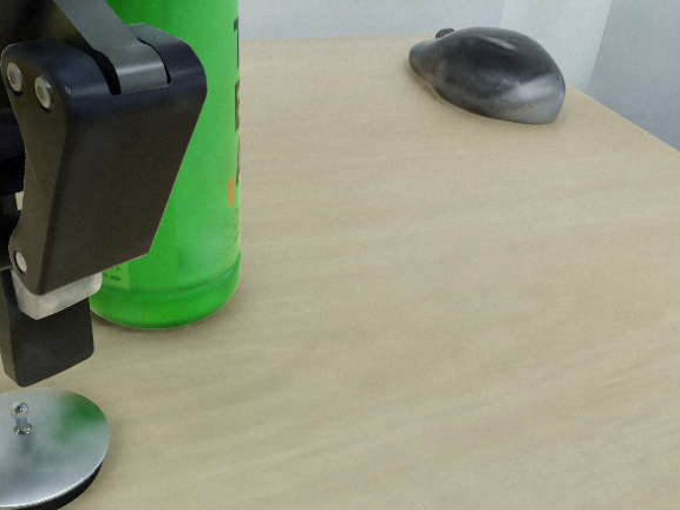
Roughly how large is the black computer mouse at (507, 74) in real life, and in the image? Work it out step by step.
Actual size ≈ 11.5 cm
Endpoints: (408, 60), (565, 83)
Size in the image = √((565 - 408)² + (83 - 60)²) = 159 px
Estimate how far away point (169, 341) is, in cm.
31.2
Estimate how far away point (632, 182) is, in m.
0.475
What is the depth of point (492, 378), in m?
0.312
